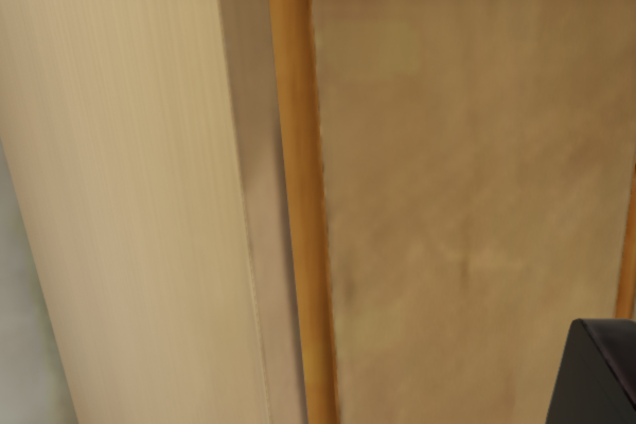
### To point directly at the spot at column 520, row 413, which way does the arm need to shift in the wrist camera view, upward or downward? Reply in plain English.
Head down to aim at the spot at column 520, row 413.

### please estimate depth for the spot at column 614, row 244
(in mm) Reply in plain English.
Roughly 383 mm from the viewpoint.

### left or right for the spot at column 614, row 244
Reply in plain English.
Right!

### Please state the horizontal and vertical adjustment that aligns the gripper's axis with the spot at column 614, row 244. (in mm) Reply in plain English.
Shift 192 mm to the right and 146 mm down.

